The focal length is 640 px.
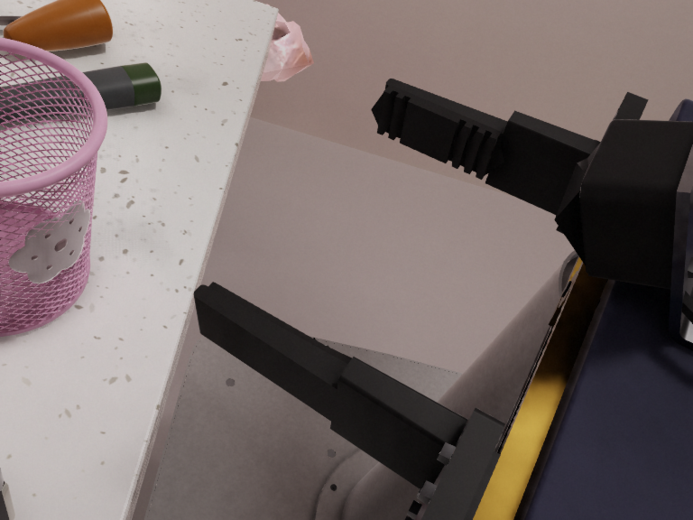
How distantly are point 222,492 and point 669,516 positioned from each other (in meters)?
0.761

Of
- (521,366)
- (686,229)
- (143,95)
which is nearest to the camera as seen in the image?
(686,229)

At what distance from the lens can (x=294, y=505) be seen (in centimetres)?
81.2

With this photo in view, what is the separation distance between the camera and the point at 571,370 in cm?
12.6

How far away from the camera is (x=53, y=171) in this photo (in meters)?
0.219

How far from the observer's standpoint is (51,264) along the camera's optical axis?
0.839 ft

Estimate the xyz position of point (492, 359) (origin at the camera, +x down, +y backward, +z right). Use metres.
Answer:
(0.083, -0.538, 0.122)

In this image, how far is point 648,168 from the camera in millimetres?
112

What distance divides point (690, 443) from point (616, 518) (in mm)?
21

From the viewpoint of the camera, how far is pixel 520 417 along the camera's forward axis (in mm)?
119

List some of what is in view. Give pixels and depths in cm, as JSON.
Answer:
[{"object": "pink mesh utensil cup", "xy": [36, 258], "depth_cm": 24.6}]

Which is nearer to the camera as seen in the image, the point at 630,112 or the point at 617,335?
the point at 617,335

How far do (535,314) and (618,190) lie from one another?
0.391 meters

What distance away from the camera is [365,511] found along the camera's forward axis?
2.414 feet

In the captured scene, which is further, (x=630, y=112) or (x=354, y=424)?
(x=630, y=112)

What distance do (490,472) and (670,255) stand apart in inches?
1.96

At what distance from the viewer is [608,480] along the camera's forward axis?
107 millimetres

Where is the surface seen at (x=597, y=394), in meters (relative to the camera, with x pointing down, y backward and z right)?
(0.024, -0.116, 0.045)
